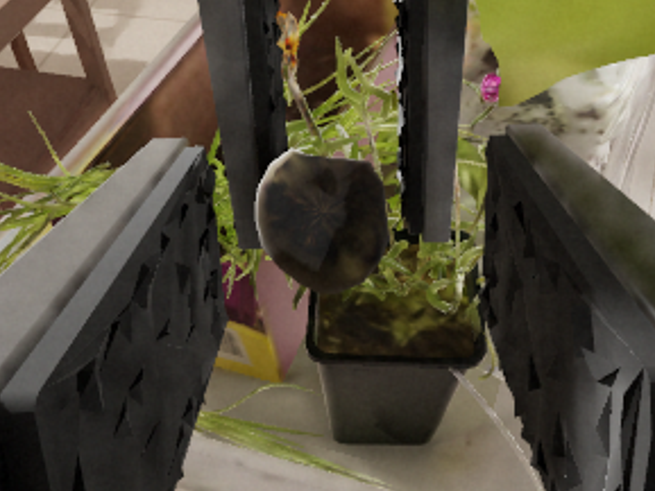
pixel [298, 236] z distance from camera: 0.099 meters.
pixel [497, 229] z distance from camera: 0.081 meters.
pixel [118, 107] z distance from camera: 0.402 meters.
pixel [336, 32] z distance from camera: 0.533 meters.
